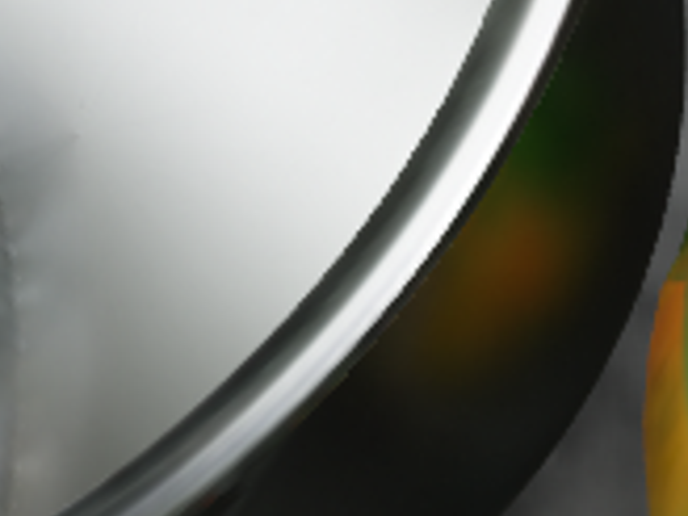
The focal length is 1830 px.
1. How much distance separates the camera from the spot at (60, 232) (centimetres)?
Depth: 24.7 cm.
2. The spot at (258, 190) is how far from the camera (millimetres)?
About 240 mm from the camera.
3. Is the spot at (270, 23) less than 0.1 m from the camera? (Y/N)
N
